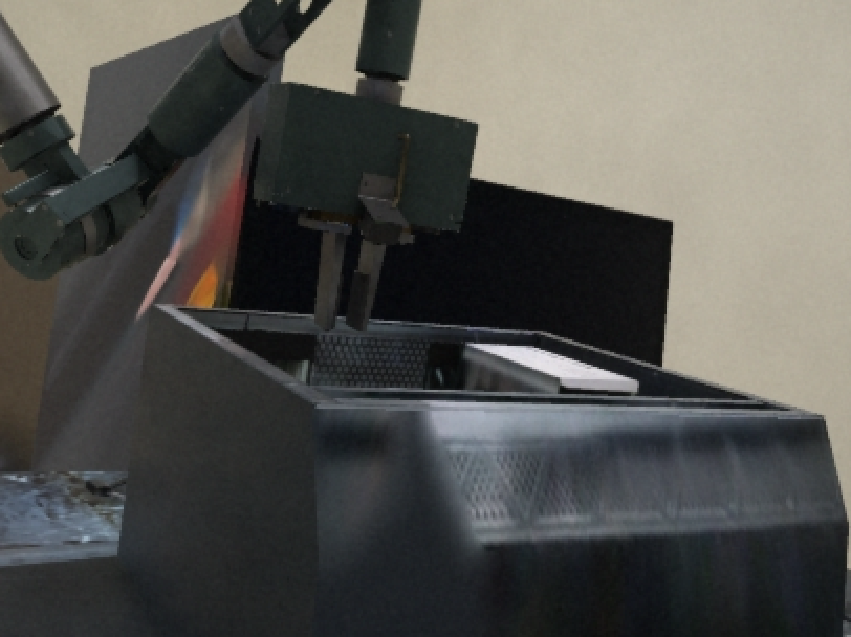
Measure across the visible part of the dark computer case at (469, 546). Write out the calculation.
Actual size ≈ 47.2 cm
Opposite edges: (121, 521), (846, 574)
Apparent size = √((846 − 121)² + (574 − 521)²) = 727 px
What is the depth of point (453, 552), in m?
0.455
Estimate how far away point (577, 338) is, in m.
1.424
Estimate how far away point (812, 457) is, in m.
0.605
